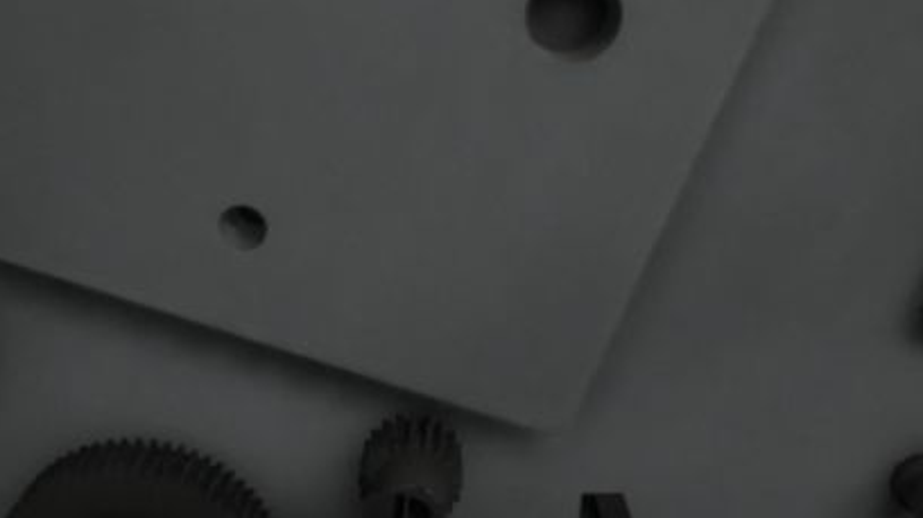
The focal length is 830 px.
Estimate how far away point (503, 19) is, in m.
0.15
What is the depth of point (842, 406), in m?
0.18
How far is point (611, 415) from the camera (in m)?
0.18
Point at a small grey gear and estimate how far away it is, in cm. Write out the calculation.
Pixel: (412, 449)
Edges: (371, 430), (452, 510)
Apparent size = sqrt((452 - 371)**2 + (510 - 430)**2) = 114 px
Real size ~ 2.5 cm
Depth = focal length * real size / apparent size = 830 * 2.5 / 114 = 18.2 cm
